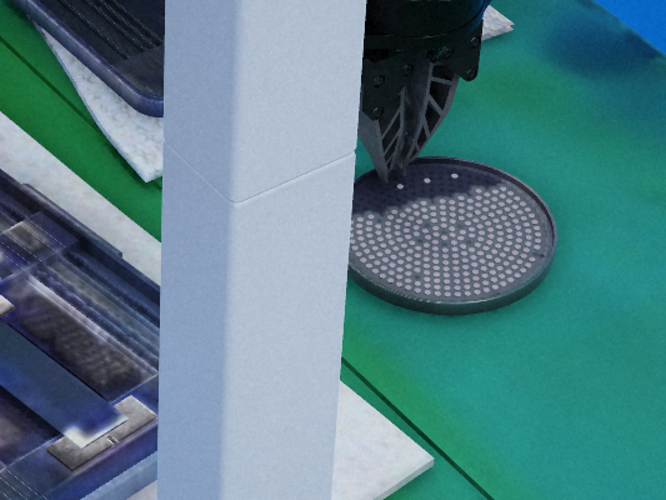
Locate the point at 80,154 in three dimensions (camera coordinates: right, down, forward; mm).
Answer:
(-116, -44, 1385)

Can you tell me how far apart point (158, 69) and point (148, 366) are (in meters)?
0.20

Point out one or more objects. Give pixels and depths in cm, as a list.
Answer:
- white mat [123,125]: 139.0 cm
- round grey tray [449,249]: 133.4 cm

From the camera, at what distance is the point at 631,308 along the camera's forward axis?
131.8 cm

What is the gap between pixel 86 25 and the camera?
1.44 meters

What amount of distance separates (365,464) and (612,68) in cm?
30.2

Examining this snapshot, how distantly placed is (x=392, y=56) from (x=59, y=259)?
0.558ft

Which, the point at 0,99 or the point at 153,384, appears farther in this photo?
the point at 0,99

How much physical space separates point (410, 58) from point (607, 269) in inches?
5.25

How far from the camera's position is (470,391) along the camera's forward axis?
1.27 metres

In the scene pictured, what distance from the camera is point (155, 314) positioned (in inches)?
50.66

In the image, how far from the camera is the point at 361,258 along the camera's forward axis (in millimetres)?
1326

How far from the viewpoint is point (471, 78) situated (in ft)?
4.37

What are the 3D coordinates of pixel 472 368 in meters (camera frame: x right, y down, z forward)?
(0.060, 0.050, 1.284)

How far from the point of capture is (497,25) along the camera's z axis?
1462mm

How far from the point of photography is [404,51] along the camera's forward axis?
4.238 feet
